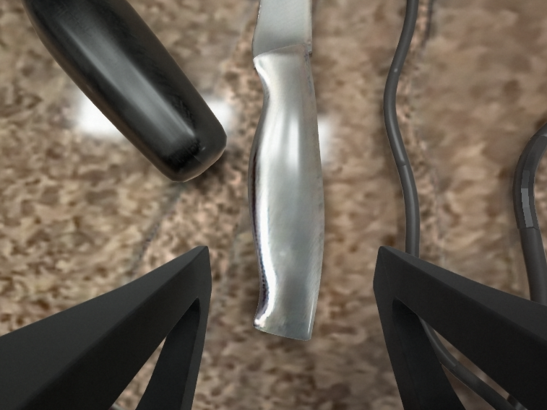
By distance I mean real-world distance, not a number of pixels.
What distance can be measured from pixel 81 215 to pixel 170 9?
8.8 cm

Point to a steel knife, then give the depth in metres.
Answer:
[293, 155], 0.117 metres

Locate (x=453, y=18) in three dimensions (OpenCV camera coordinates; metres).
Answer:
(0.070, -0.073, 0.127)

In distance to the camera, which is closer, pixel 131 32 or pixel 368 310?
pixel 131 32

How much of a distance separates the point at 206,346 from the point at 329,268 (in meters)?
0.06

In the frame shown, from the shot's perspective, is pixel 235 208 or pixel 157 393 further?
pixel 235 208

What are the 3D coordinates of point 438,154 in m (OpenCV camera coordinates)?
(0.065, -0.020, 0.128)

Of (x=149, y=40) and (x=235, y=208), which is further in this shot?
(x=235, y=208)

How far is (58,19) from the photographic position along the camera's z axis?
98 millimetres

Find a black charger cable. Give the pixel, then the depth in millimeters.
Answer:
(410,214), 117 millimeters

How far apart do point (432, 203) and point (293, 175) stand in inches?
2.25

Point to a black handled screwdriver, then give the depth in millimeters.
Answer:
[160, 128], 100 millimeters

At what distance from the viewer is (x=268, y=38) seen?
12.4 centimetres

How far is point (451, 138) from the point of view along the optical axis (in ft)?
0.42

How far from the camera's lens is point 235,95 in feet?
0.42

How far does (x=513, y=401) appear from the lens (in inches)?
4.39

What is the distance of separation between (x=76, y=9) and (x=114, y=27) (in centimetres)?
1.2

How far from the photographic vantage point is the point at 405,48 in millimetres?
122

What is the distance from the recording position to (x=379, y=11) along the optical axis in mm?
127

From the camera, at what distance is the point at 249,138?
0.419 feet
